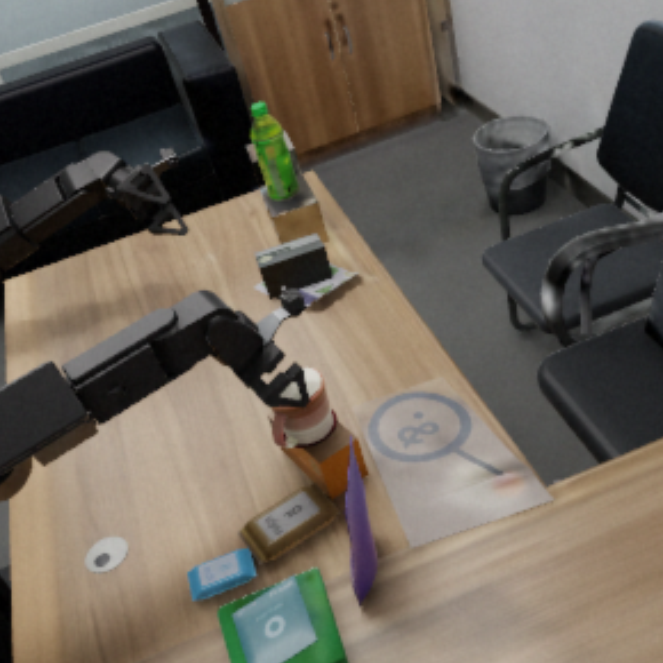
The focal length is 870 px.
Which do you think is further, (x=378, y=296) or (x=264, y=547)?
(x=378, y=296)

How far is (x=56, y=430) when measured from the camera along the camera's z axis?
0.99 metres

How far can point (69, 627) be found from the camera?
1205mm

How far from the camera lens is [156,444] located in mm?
1466

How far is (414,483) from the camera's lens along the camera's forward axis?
4.135 feet

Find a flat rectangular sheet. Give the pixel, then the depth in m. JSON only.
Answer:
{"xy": [453, 460], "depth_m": 1.277}

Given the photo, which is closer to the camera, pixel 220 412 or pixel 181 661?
pixel 181 661

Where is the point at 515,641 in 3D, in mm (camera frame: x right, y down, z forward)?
(222, 375, 1028)

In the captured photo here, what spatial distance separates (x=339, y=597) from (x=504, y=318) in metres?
1.74

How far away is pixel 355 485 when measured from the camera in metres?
1.09

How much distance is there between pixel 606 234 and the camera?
186.1cm

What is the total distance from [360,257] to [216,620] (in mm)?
847

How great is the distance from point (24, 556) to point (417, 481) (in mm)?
611

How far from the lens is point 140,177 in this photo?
5.093 ft

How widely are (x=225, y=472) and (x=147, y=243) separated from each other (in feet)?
2.68

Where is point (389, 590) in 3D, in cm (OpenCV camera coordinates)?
(7.7, 34.2, 112.7)

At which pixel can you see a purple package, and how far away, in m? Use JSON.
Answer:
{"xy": [357, 531], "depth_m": 1.077}

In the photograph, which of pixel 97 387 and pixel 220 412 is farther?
pixel 220 412

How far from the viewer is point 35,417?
3.268 ft
